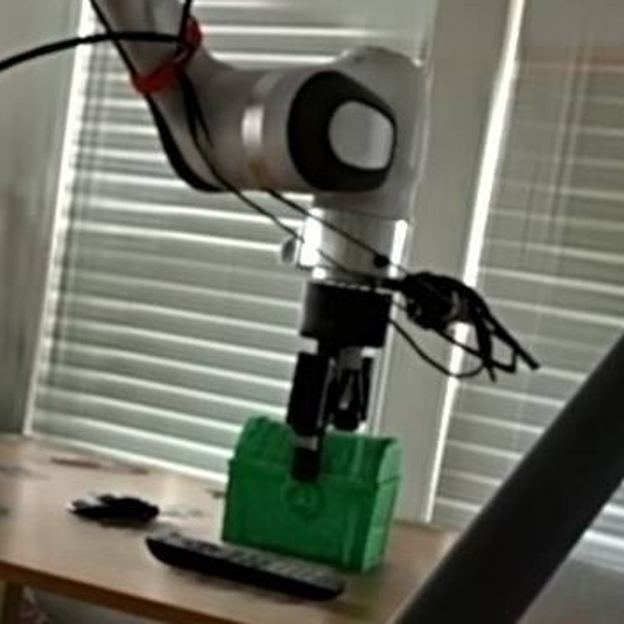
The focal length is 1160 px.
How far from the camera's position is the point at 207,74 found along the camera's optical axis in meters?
0.923

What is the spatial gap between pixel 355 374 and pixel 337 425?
0.211ft

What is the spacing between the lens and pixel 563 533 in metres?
0.340

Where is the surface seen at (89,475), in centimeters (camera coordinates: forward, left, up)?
(119.2, 23.1, -16.9)

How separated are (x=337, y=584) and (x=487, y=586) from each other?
496 millimetres

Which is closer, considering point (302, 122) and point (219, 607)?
point (219, 607)

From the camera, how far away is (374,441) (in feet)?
3.073

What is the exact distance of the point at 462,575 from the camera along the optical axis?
1.081ft

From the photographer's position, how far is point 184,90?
0.888 m

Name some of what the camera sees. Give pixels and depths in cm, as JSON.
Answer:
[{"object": "black remote", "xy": [307, 582], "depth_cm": 79.7}, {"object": "green treasure chest", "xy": [355, 538], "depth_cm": 91.5}, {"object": "toy car", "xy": [89, 508], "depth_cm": 96.3}]

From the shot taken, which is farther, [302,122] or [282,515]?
[282,515]

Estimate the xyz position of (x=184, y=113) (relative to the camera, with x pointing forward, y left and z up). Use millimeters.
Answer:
(914, 99, 152)

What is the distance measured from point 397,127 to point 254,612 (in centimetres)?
38.7

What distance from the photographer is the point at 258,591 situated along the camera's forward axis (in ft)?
2.653

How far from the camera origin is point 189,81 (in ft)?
2.901

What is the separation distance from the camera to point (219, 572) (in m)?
0.821
